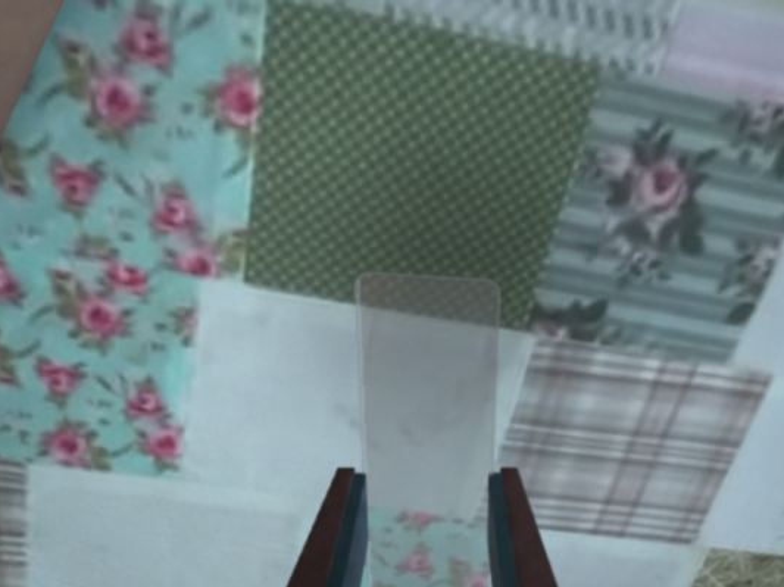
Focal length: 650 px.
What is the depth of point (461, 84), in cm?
17.8
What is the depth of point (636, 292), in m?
0.208
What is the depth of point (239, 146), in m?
0.182
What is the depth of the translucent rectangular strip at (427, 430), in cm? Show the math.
Physical span ≈ 3.2 cm
Endpoints: (360, 430), (495, 430)
Apparent span = 495 - 360 = 135 px
Depth = focal length * physical span / apparent span = 650 * 3.2 / 135 = 15.4 cm
